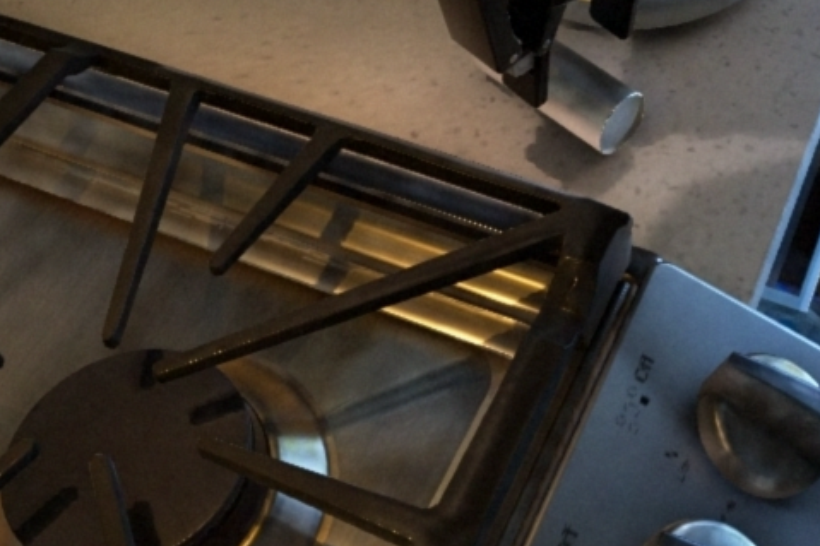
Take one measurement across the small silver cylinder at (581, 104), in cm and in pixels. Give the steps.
Physical size ≈ 3.0 cm
Edge pixels: (567, 128), (604, 70)
Apparent size = √((604 - 567)² + (128 - 70)²) = 69 px
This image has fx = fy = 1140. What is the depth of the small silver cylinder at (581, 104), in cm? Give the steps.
Depth = focal length × physical size / apparent size = 1140 × 3.0 / 69 = 49.6 cm
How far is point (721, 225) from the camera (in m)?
0.489
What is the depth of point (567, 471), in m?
0.383
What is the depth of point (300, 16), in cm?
57.3
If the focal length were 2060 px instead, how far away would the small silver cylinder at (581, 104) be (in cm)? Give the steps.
Depth = focal length × physical size / apparent size = 2060 × 3.0 / 69 = 89.6 cm
